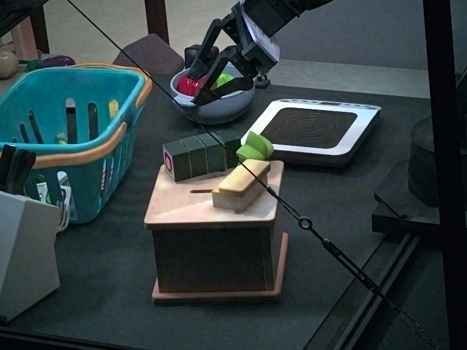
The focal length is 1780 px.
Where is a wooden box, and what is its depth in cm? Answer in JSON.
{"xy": [242, 249], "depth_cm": 203.7}
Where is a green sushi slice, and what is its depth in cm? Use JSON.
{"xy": [177, 152], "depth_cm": 209.6}
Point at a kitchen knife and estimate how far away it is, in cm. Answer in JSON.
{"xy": [19, 155], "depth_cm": 206.8}
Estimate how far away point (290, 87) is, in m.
2.598
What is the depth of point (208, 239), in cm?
203.5
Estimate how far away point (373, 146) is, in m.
2.400
